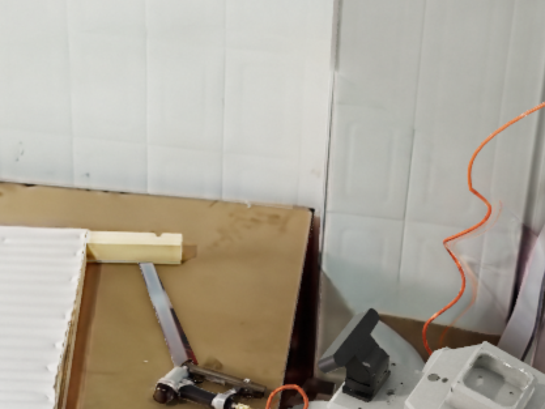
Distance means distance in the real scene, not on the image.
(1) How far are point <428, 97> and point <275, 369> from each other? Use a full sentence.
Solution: The Euclidean distance from point <428, 97> to point <275, 369> measures 0.74 meters.
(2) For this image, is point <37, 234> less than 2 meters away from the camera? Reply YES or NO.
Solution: NO
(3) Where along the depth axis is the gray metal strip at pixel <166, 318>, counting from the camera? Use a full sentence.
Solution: The depth of the gray metal strip at pixel <166, 318> is 4.15 meters.
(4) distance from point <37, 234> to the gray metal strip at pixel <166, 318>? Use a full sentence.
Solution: The real-world distance between point <37, 234> and the gray metal strip at pixel <166, 318> is approximately 0.42 meters.
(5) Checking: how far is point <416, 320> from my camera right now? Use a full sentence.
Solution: Relative to the camera, point <416, 320> sits at a depth of 4.48 meters.
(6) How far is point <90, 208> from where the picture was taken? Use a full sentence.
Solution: Point <90, 208> is at a depth of 4.52 meters.
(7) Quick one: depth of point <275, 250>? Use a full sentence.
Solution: The distance from the camera to point <275, 250> comes out to 4.40 meters.
